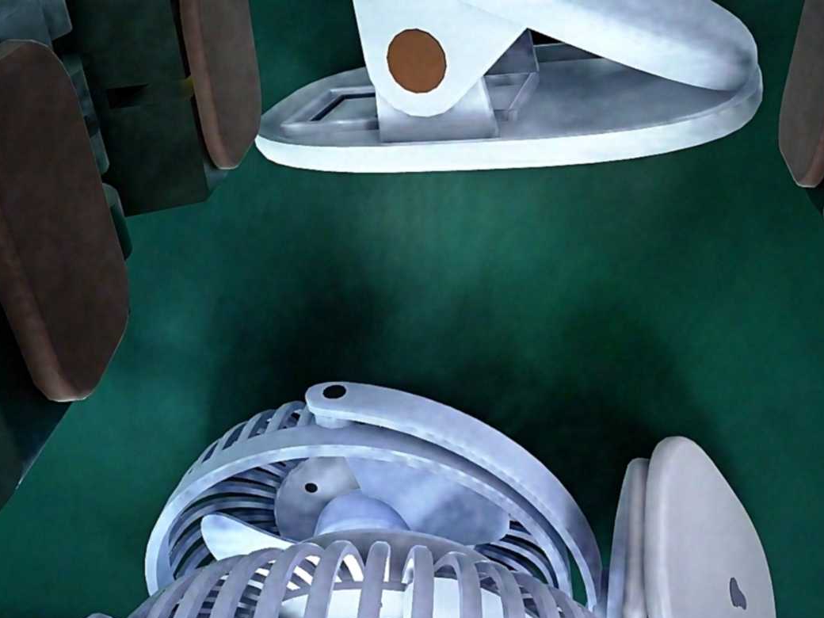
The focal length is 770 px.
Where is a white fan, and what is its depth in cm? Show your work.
Position in the image: (394, 474)
Edge pixels: (194, 463), (773, 601)
Span in pixels = √((773 - 194)² + (601 - 463)²) = 595 px
Physical span ≈ 18.6 cm
Depth = focal length × physical span / span in pixels = 770 × 18.6 / 595 = 24.1 cm
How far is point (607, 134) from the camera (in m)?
0.137
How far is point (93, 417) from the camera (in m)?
0.282
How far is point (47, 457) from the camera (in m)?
0.294
